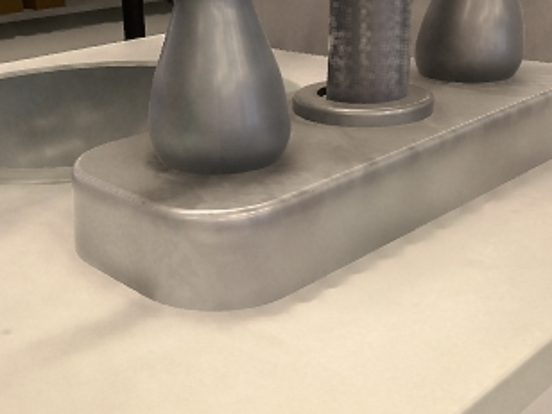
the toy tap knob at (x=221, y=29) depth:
5.4 inches
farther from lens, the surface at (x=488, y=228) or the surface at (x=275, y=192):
The surface at (x=488, y=228)
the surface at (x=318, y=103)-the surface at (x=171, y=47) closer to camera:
The surface at (x=171, y=47)
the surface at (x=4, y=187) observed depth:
7.5 inches
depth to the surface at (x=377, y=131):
6.7 inches
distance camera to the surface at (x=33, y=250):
6.1 inches
